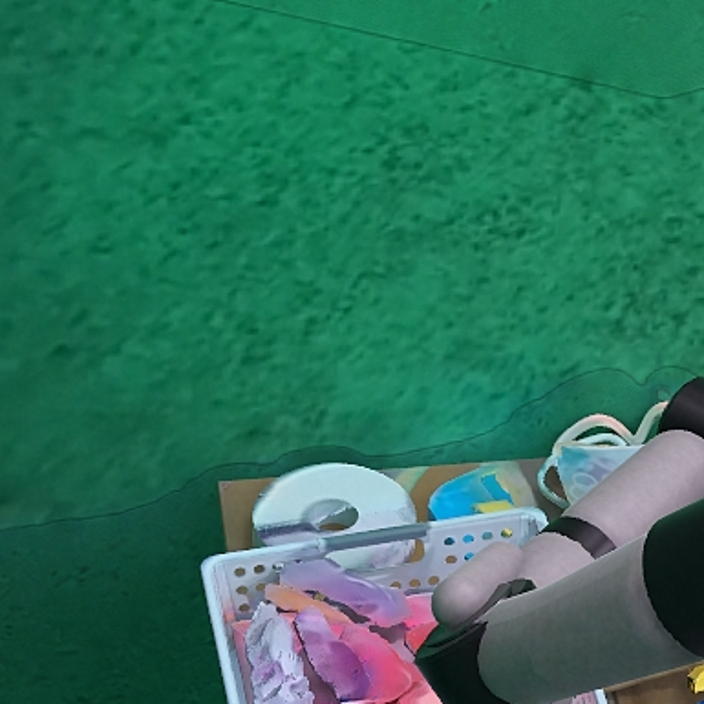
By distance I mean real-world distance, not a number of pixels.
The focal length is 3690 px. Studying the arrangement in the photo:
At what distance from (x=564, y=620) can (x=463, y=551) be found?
59.1cm

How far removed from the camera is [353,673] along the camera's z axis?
102.96 inches

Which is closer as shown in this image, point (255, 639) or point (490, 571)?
point (490, 571)

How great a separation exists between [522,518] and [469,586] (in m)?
0.48

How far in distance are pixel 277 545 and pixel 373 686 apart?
0.486 feet

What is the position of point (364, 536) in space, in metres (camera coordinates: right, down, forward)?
(0.009, 0.135, 2.698)

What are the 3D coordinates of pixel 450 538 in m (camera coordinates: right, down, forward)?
(0.076, 0.143, 2.821)

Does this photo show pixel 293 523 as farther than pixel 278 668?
Yes

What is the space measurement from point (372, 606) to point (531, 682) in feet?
1.68

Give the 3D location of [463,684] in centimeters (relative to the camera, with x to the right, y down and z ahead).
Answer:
(6.7, 20.0, 221.3)

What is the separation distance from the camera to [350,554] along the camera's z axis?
2.78 m

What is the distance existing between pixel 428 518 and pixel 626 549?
757mm

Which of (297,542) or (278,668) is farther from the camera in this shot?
(297,542)

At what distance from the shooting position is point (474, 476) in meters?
2.88

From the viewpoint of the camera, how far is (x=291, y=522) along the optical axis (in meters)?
2.81

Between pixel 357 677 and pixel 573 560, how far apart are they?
344 mm

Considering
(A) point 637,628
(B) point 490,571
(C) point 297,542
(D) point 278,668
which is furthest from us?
(C) point 297,542

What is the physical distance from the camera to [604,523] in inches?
92.12

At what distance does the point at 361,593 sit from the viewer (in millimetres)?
2687

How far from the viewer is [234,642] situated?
2702 mm

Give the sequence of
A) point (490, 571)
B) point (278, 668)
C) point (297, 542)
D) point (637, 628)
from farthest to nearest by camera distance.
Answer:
point (297, 542), point (278, 668), point (490, 571), point (637, 628)

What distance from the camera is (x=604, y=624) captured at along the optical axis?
6.888 ft

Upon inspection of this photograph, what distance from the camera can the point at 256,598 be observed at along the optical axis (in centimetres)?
271.2
